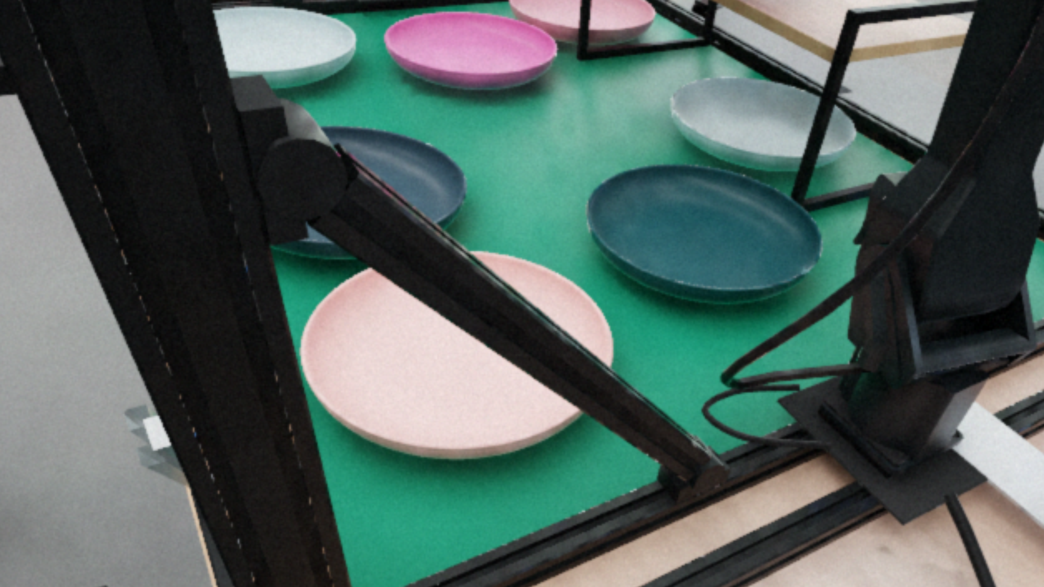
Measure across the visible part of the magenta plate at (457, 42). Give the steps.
Real size ≈ 20.0 cm
Edge pixels: (387, 50), (556, 50)
Size in the image = 556 - 387 = 169 px
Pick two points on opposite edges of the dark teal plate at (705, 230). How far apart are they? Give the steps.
Real size ≈ 19.8 cm
Edge pixels: (587, 211), (819, 257)
Size in the image = √((819 - 587)² + (257 - 211)²) = 237 px
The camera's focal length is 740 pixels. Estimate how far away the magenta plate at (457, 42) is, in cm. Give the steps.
Depth = focal length × real size / size in the image = 740 × 20.0 / 169 = 87.6 cm
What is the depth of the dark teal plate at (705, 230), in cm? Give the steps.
Depth = focal length × real size / size in the image = 740 × 19.8 / 237 = 61.8 cm
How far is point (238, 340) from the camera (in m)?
0.209
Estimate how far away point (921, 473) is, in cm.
45.1
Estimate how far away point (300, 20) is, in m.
0.882
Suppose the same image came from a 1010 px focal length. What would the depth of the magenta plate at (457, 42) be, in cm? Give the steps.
Depth = focal length × real size / size in the image = 1010 × 20.0 / 169 = 119.5 cm
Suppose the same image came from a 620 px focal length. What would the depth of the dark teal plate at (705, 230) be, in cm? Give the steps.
Depth = focal length × real size / size in the image = 620 × 19.8 / 237 = 51.8 cm
